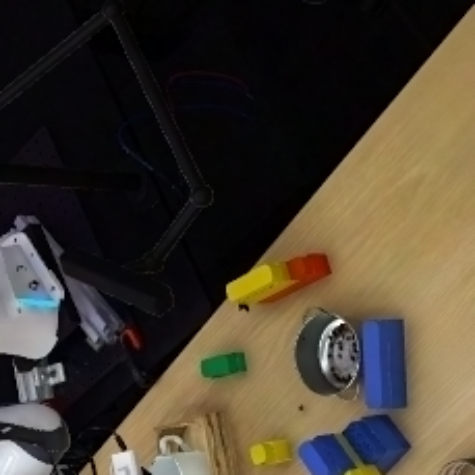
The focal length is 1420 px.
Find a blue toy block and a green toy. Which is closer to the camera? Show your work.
Blue toy block: pixel (326, 461), depth ~ 193.1 cm
Green toy: pixel (220, 366), depth ~ 221.0 cm
Compare the depths: 193.1 < 221.0
Closer: blue toy block
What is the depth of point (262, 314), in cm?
219.6
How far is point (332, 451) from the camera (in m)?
1.954
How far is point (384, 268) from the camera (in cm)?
202.6
